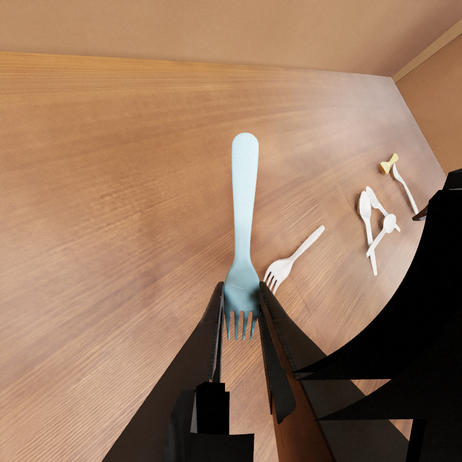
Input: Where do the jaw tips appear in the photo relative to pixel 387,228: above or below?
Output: In the photo, the jaw tips are below pixel 387,228.
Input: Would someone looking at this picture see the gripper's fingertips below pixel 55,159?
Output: Yes.
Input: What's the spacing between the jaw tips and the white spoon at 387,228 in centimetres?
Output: About 38.8 cm from the white spoon at 387,228.
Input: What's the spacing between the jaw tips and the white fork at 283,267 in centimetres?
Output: About 10.9 cm from the white fork at 283,267.
